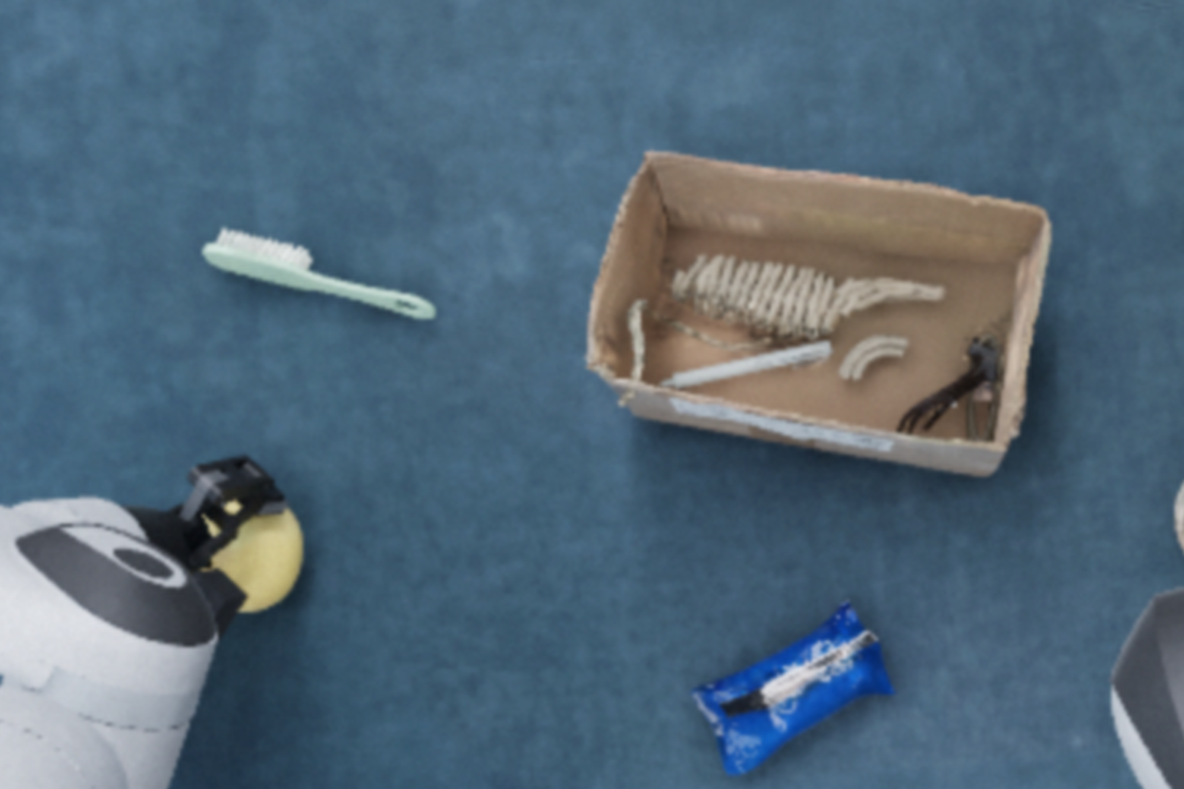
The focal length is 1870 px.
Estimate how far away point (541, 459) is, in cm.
121.8
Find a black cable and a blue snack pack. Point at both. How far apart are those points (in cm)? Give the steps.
Black cable: pixel (983, 389), depth ≈ 114.2 cm
Blue snack pack: pixel (756, 692), depth ≈ 112.9 cm
Difference across the image ≈ 23.1 cm
Depth difference = 114.2 - 112.9 = 1.3 cm
Straight-line distance = sqrt(difference across the image^2 + depth difference^2) = sqrt(23.1^2 + 1.3^2) = 23.1 cm
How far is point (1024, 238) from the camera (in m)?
1.07
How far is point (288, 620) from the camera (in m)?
1.24
